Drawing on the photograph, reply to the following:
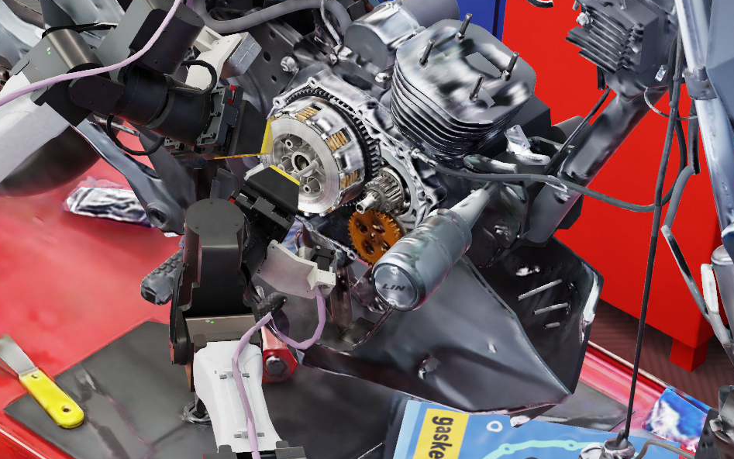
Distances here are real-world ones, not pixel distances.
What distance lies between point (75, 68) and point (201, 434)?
25.38 inches

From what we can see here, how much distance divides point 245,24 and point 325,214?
222 mm

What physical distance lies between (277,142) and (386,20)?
0.570ft

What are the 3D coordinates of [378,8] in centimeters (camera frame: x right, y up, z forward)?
(1.2, 23.1, 286.8)

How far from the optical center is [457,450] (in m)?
3.14

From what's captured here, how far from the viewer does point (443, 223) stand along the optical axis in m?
2.69

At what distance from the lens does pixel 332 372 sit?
116.25 inches

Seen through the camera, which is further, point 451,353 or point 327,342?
point 327,342

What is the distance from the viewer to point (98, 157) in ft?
10.79

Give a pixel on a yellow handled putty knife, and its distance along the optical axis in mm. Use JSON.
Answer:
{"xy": [47, 392], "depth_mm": 3175}

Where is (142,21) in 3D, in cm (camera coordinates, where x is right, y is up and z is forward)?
(-22.0, 20.3, 267.2)

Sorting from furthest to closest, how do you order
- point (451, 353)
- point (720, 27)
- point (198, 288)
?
point (451, 353) → point (198, 288) → point (720, 27)

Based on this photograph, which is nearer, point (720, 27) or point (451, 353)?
point (720, 27)

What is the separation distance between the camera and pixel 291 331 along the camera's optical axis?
331.4 centimetres

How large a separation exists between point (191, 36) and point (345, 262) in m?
0.47

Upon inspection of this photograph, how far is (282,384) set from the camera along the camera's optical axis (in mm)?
3230

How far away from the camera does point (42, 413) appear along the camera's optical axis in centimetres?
316.2

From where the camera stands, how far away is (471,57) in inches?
110.75
